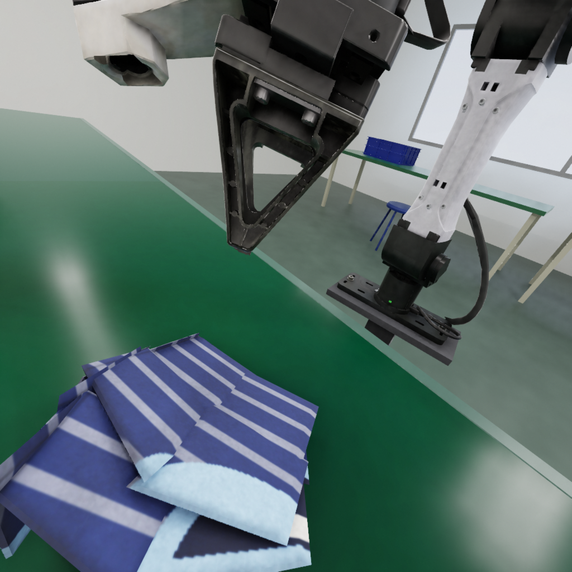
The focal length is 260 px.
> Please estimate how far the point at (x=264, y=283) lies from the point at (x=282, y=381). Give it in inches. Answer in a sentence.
Taking depth into account, the point at (x=264, y=283) and the point at (x=282, y=381) are 8.0 in apart.
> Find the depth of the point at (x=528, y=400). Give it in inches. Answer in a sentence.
The camera's distance to the point at (x=528, y=400) comes out to 55.3 in.
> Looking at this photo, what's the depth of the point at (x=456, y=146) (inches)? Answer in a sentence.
Seen from the camera, the point at (x=456, y=146) lies at a depth of 12.4 in.
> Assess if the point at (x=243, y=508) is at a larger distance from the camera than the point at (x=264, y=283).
Nope.
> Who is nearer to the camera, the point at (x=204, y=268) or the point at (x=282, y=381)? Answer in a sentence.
Between the point at (x=204, y=268) and the point at (x=282, y=381), the lens is nearest to the point at (x=282, y=381).
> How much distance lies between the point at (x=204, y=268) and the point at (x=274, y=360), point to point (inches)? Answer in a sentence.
Between the point at (x=204, y=268) and the point at (x=274, y=360), the distance is 9.0 in.
